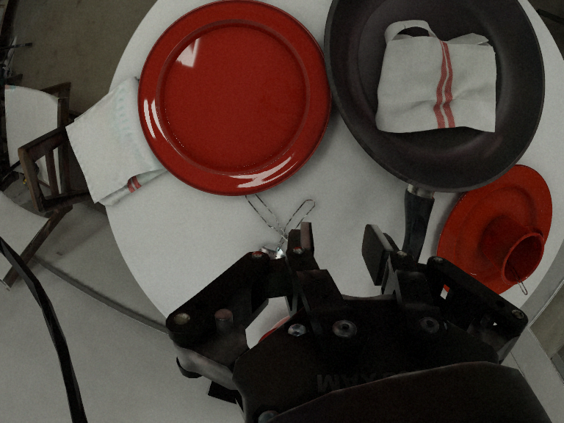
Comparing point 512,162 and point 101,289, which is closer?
point 512,162

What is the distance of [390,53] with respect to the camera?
0.26 m

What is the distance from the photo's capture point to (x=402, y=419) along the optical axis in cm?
2.8

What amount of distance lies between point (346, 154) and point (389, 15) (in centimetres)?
19.8

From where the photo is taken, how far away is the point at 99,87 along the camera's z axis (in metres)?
1.01

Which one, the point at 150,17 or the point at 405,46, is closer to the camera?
the point at 405,46

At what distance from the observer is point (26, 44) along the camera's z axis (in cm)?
86.6

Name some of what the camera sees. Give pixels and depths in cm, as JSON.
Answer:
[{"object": "red mug", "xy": [504, 247], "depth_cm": 30.2}, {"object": "white red striped towel", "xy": [406, 89], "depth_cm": 28.1}, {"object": "white cloth", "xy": [110, 176], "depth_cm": 36.7}]

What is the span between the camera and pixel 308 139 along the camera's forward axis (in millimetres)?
323

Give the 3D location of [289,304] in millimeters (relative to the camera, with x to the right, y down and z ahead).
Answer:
(3, 42, 117)

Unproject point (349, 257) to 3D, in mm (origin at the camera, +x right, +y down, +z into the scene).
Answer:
(104, 71, 409)

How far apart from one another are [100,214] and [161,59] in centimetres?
116.8

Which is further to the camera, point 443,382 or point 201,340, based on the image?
point 201,340

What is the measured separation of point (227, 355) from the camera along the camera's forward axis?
0.239 feet

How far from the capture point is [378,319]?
0.273 ft

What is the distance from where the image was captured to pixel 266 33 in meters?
0.29

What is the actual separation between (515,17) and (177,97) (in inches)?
18.89

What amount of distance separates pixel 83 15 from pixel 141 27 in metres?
1.21
